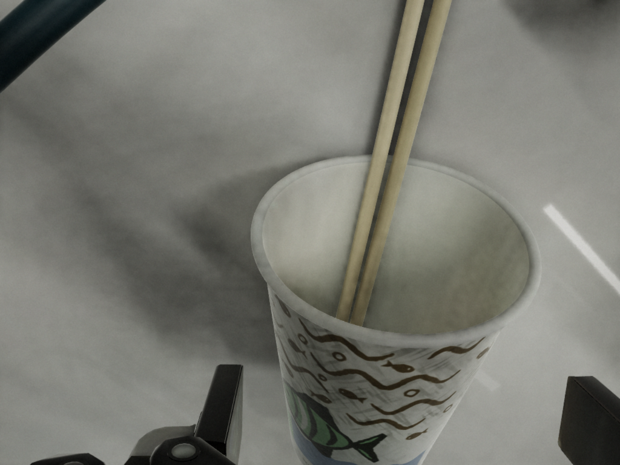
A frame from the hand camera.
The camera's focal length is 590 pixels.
Taking depth into account, what's the distance between the wooden chopstick at x=380, y=240 and the point at x=180, y=344, in metres?
Measured point to point, the wooden chopstick at x=380, y=240 and the point at x=180, y=344 are 0.107 metres apart.

For this photo, is the point at x=423, y=462 or the wooden chopstick at x=380, y=240 closer to the camera?
Checking the point at x=423, y=462 against the wooden chopstick at x=380, y=240, the one with less depth is the wooden chopstick at x=380, y=240.

what depth is the point at x=180, y=344 at
[metres]
Seen from the camera, the point at x=180, y=344 lies at a depth of 0.266 metres.

